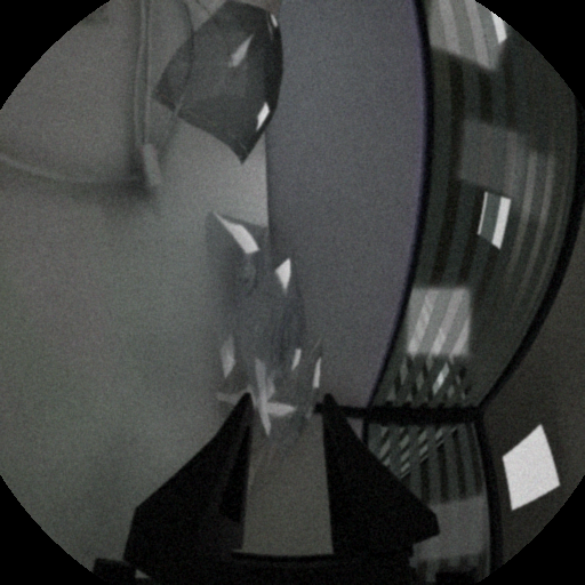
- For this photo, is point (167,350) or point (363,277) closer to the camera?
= point (167,350)
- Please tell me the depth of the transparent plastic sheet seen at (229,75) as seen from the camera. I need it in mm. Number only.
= 73
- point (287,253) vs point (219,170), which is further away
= point (287,253)
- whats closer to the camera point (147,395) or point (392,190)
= point (147,395)
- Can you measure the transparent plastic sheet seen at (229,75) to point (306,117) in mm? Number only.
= 100
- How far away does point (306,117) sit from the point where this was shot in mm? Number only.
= 154
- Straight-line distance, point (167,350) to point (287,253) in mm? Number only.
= 150
